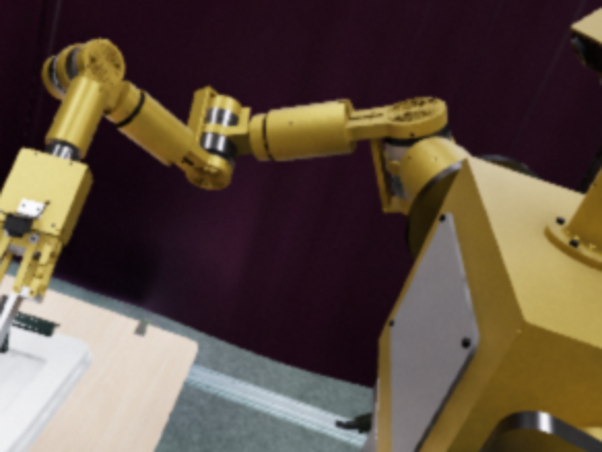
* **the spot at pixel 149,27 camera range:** 1.87 meters.
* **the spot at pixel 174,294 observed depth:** 2.21 meters.
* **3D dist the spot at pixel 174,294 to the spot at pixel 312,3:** 1.09 meters.
